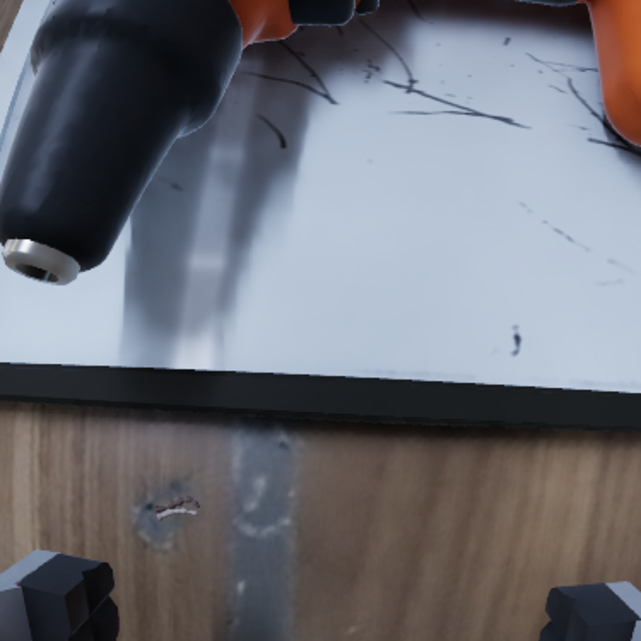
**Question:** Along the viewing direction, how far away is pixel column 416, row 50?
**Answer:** 14.7 centimetres.

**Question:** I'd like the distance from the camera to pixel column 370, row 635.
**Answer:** 13.0 centimetres.

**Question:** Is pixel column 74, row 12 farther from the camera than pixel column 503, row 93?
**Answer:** No.

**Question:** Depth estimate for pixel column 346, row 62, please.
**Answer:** 14.8 centimetres.

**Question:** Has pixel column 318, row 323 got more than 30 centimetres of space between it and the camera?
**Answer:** No.

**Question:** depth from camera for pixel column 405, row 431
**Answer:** 13.9 centimetres.

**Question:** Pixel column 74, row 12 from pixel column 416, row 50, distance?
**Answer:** 10.0 centimetres.

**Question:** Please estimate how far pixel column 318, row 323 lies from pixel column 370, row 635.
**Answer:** 8.9 centimetres.

